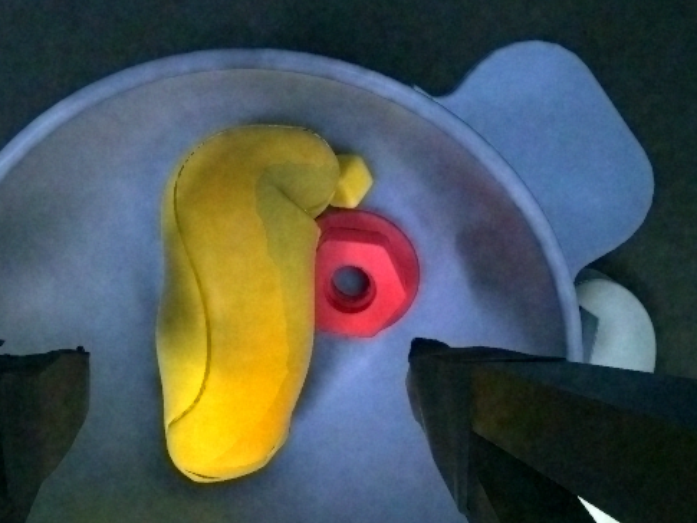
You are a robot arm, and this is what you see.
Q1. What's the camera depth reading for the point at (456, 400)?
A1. Estimated at 3.2 inches.

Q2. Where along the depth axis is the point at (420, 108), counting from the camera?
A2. It's roughly 3.4 inches from the lens.

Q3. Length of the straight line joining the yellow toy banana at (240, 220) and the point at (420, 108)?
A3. Close to 1.6 inches.

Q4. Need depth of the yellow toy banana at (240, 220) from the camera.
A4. It's 4.1 inches away.

